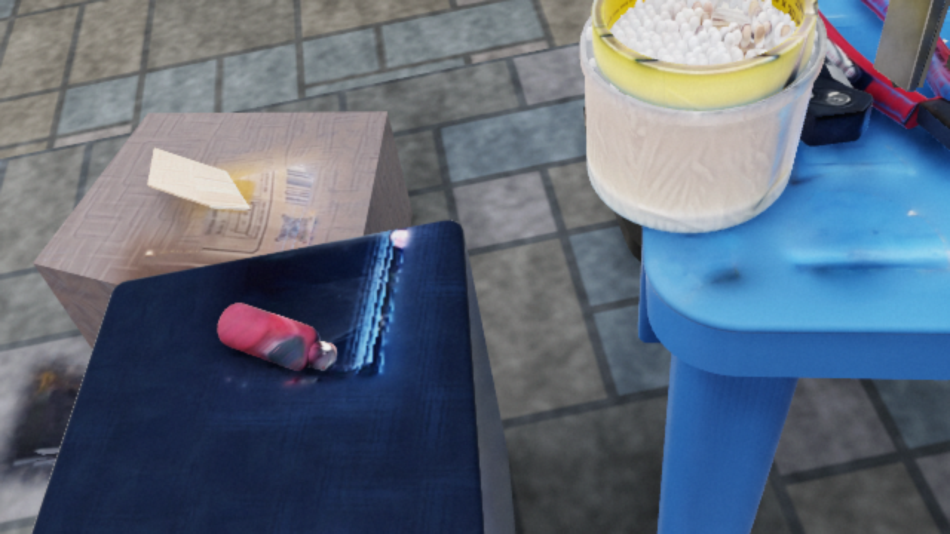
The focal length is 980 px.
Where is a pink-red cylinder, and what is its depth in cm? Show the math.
Position in the image: (278, 334)
Edges: (219, 318), (336, 360)
Apparent size = √((336 - 219)² + (360 - 318)²) = 124 px
True size ≈ 8.2 cm
Distance = focal length · true size / apparent size = 980 · 8.2 / 124 = 64.8 cm
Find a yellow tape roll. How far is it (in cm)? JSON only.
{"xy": [659, 76], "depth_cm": 36.6}
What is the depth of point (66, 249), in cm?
98.0
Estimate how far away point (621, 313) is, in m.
1.031
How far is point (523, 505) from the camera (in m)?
0.896
